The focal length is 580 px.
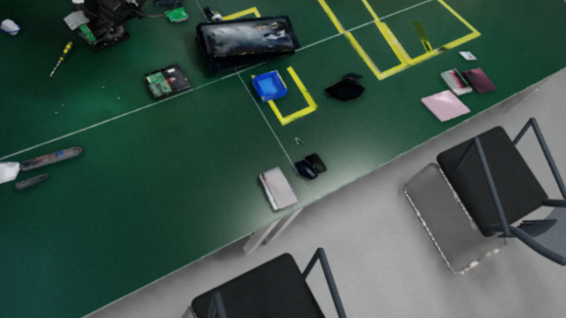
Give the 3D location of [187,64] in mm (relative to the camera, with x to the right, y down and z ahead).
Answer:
(-371, -368, 2311)

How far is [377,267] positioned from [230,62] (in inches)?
53.22

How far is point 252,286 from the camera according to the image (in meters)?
2.321

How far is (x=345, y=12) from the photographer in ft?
8.664

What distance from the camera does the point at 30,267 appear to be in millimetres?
1866

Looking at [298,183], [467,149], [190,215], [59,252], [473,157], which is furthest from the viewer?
[473,157]

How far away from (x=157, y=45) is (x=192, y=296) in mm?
1144

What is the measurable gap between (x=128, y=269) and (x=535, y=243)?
1678mm

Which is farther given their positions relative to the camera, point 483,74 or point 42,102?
point 483,74

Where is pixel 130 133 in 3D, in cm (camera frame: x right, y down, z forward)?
(-54.8, -9.3, 213.4)

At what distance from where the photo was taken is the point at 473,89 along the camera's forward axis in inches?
104.88

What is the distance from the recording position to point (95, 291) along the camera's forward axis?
188.7 centimetres

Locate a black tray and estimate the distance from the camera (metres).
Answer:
(225, 37), 2.318 metres

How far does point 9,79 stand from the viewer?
6.877 ft

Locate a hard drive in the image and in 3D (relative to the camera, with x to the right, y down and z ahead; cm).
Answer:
(174, 82), at (-41.1, -29.0, 223.9)

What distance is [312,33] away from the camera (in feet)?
8.334

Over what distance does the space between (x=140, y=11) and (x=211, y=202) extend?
75.8 centimetres

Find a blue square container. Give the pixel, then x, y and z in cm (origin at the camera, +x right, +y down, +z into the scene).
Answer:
(274, 89), at (-3.3, -28.1, 236.9)

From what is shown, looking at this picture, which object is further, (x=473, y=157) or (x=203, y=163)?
(x=473, y=157)

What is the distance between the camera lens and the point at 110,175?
2053mm
